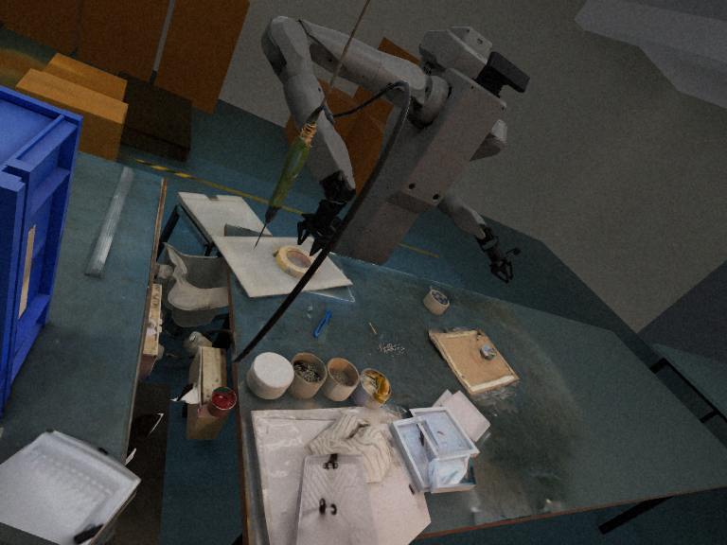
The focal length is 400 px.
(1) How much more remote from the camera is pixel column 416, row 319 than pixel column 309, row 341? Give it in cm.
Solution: 36 centimetres.
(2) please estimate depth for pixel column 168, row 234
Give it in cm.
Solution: 174 centimetres.
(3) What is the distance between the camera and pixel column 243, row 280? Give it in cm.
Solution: 104 centimetres.
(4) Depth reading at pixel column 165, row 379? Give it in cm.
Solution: 160 centimetres.
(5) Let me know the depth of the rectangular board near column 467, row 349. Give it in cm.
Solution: 139 centimetres.
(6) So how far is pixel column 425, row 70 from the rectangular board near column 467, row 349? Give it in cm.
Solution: 103 centimetres.
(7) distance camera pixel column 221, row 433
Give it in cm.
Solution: 155 centimetres.
